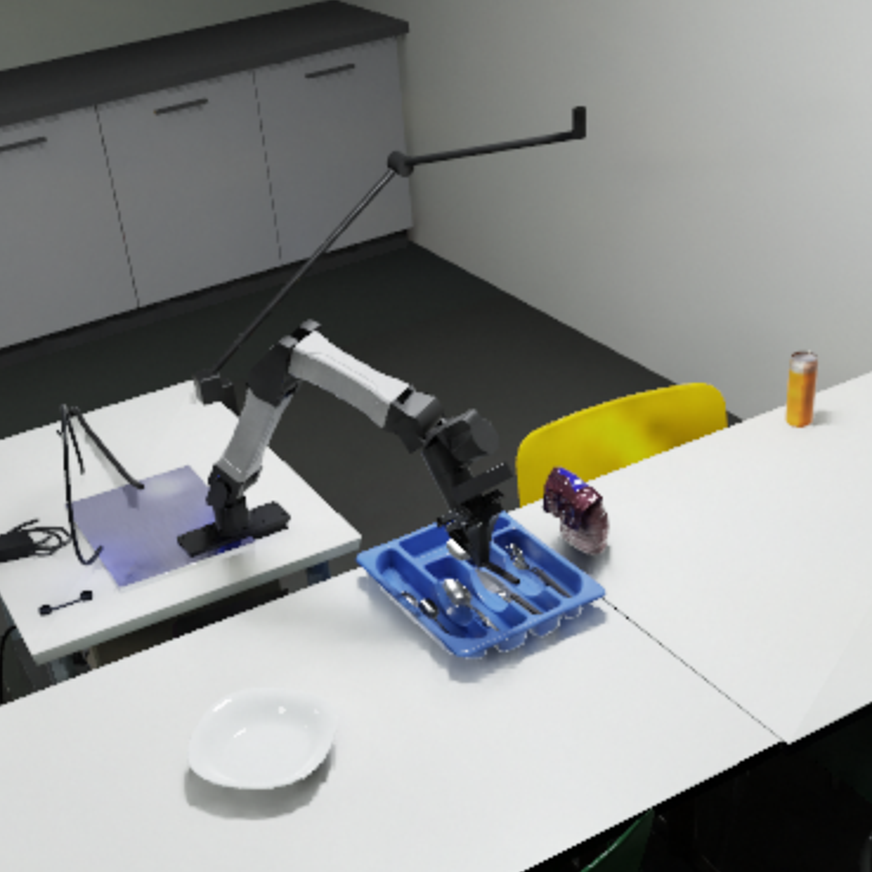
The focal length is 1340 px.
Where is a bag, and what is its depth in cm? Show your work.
Position in the image: (573, 509)
Edges: (546, 481), (607, 542)
Apparent size = √((607 − 546)² + (542 − 481)²) = 86 px
Actual size ≈ 14.8 cm
Distance from the camera = focal length × actual size / apparent size = 1340 × 14.8 / 86 = 230.6 cm
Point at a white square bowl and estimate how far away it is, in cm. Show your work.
Position in the image: (265, 719)
Edges: (189, 738), (333, 738)
Apparent size = 333 − 189 = 144 px
Actual size ≈ 21.1 cm
Distance from the camera = focal length × actual size / apparent size = 1340 × 21.1 / 144 = 196.3 cm
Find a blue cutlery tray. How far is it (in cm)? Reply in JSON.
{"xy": [412, 565], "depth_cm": 225.6}
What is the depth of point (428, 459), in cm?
205.3
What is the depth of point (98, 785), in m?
1.936
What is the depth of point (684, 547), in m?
2.309
